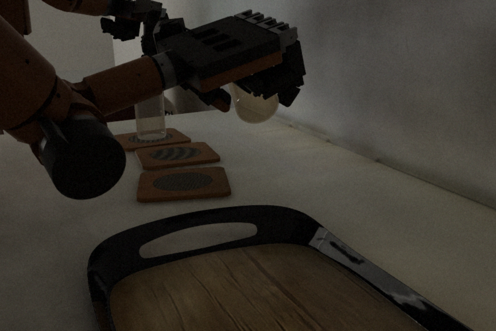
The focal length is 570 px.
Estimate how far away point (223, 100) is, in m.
0.851
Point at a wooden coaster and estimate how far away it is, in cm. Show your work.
Location: (179, 187)
Edges: (137, 187), (228, 181)
Size in pixels = √((228 − 137)² + (187 − 181)²) = 91 px
Physical size ≈ 14.9 cm
Depth = focal length × physical size ÷ size in pixels = 570 × 14.9 ÷ 91 = 93.3 cm
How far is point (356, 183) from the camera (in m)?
0.930
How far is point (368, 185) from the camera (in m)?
0.916
